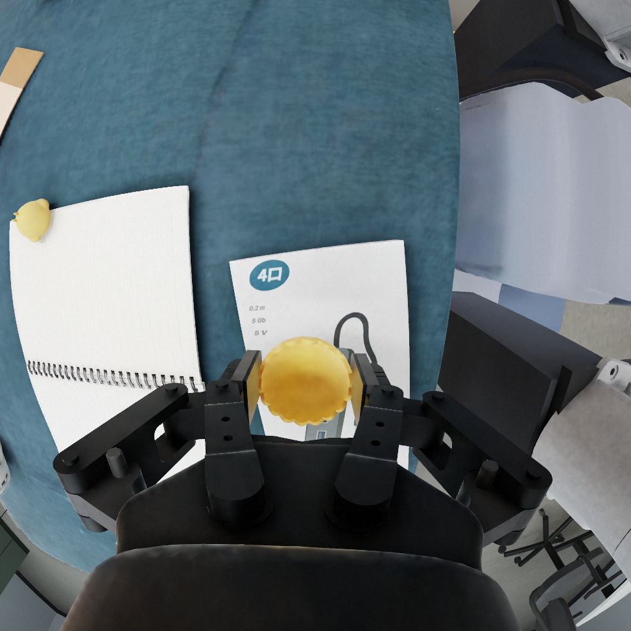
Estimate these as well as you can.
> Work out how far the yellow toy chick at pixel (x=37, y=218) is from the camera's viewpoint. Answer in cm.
17.7 centimeters
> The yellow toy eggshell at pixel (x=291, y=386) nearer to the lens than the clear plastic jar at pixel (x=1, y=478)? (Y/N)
Y
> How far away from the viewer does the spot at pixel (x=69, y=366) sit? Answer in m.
0.224 meters
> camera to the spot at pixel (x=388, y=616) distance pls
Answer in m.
0.019 meters
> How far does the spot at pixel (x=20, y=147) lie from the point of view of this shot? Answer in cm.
17.8 centimeters
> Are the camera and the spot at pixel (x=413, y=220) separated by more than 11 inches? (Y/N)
N
